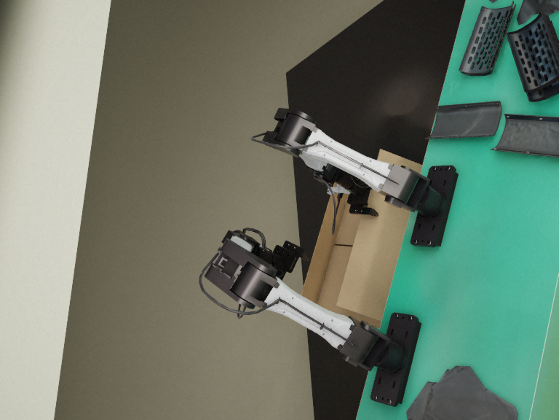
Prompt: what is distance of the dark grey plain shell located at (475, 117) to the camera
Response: About 5.2ft

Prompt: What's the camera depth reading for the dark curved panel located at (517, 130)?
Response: About 4.9ft

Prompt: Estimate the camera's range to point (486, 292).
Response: About 4.6ft

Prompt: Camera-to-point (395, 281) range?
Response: About 5.2ft

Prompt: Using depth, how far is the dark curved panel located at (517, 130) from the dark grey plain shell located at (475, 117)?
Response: About 0.4ft

